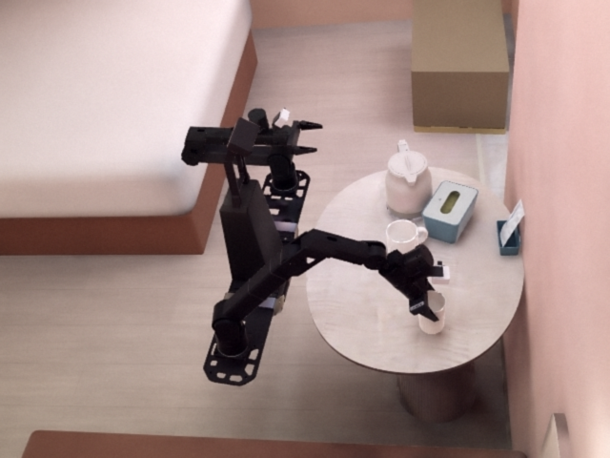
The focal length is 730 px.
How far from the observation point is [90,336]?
3090 mm

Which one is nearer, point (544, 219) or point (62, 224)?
point (544, 219)

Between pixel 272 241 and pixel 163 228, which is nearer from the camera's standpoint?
pixel 272 241

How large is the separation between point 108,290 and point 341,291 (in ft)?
4.984

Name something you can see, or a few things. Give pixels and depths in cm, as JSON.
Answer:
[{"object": "white kettle", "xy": [405, 179], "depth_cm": 213.5}, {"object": "white packet", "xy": [508, 225], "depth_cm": 209.4}, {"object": "blue grey tissue box", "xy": [452, 233], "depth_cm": 212.2}]

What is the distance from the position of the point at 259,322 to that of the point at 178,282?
3.884ft

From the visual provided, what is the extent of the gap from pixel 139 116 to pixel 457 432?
183.3 centimetres

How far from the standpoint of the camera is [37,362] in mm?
3033

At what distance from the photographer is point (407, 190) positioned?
215.5cm

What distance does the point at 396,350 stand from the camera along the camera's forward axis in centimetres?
193.5

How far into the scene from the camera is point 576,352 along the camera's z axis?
1279 mm

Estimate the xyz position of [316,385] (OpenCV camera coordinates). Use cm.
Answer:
(4.5, 58.9, 277.4)

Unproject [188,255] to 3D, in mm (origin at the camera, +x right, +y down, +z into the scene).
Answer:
(-531, 119, 3341)

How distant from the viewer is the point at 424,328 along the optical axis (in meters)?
1.914

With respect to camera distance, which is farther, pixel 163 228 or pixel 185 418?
pixel 163 228

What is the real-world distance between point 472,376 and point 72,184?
176.1cm

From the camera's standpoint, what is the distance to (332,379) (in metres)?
2.782

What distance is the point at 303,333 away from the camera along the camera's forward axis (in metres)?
2.948
